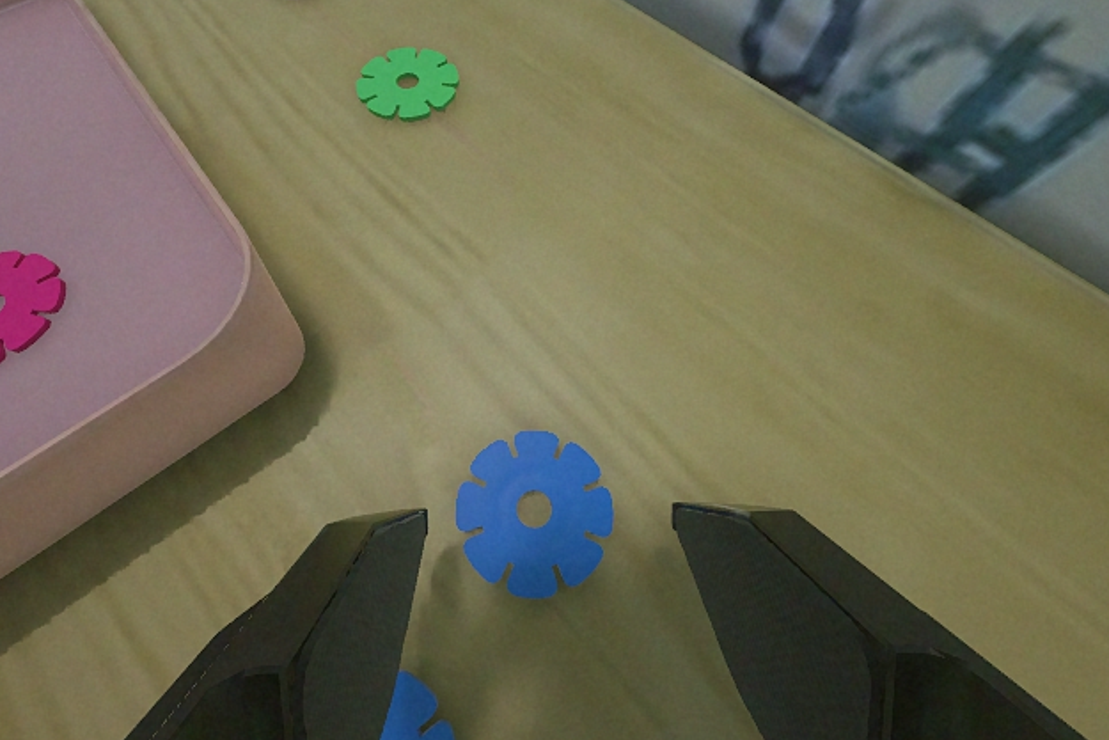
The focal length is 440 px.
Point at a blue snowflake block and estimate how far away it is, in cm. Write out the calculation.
Location: (524, 474)
Edges: (467, 481), (601, 547)
Apparent size = sqrt((601 - 467)^2 + (547 - 481)^2) = 149 px
Real size: about 3.9 cm
Depth = focal length * real size / apparent size = 440 * 3.9 / 149 = 11.5 cm
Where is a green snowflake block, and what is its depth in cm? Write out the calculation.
Location: (430, 70)
Edges: (356, 85), (459, 85)
Apparent size = 459 - 356 = 103 px
Real size: about 4.2 cm
Depth = focal length * real size / apparent size = 440 * 4.2 / 103 = 17.9 cm
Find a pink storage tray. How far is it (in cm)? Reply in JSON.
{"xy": [151, 219], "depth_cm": 15.5}
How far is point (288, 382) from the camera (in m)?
0.132
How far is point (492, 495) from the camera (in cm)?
11.9
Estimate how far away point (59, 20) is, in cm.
19.8
